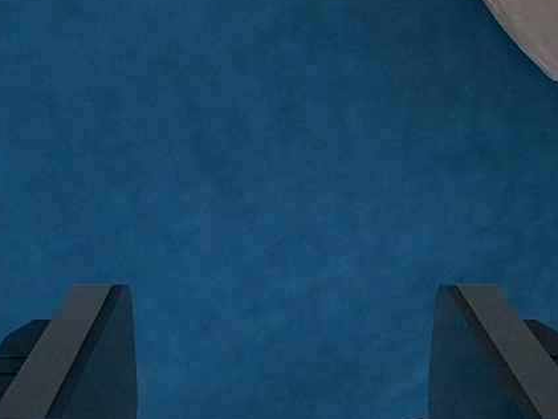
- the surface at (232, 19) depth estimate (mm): 326
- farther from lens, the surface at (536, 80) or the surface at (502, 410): surface at (536, 80)
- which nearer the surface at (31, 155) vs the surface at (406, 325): surface at (31, 155)
